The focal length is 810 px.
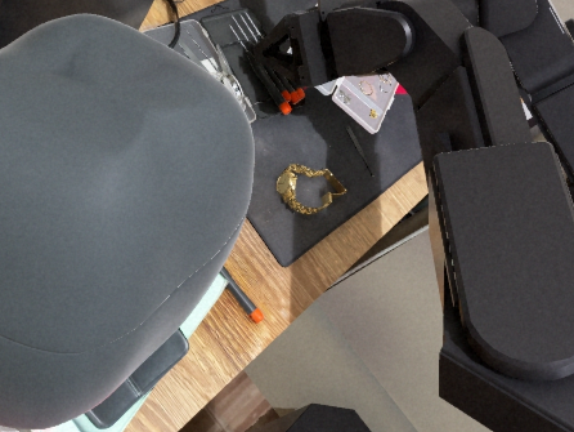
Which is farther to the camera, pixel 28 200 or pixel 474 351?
pixel 474 351

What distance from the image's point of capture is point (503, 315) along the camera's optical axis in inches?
18.86

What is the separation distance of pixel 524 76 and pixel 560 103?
0.045m

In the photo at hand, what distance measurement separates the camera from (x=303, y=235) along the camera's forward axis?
789 mm

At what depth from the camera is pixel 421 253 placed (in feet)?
3.983

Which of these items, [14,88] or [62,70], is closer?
[14,88]

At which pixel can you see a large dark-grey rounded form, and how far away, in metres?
[43, 243], 0.404 metres

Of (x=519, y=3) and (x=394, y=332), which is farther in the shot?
(x=394, y=332)

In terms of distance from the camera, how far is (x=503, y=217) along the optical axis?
1.706 ft

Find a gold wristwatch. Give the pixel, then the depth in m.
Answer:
(290, 182), 0.777 m

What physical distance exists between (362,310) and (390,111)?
1.588 ft

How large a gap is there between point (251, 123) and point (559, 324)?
0.423 metres

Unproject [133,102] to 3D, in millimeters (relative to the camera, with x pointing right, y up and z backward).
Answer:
(-83, 61, -435)

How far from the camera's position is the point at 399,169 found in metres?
0.909

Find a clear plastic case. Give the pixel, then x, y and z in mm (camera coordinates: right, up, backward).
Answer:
(354,110), at (76, 118, -909)

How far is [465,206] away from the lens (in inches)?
20.82

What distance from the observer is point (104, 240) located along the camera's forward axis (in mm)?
410

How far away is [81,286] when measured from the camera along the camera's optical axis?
0.417 metres

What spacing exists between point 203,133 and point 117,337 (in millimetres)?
124

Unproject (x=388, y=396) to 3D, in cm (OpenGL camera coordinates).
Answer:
(17.2, -30.7, -140.6)
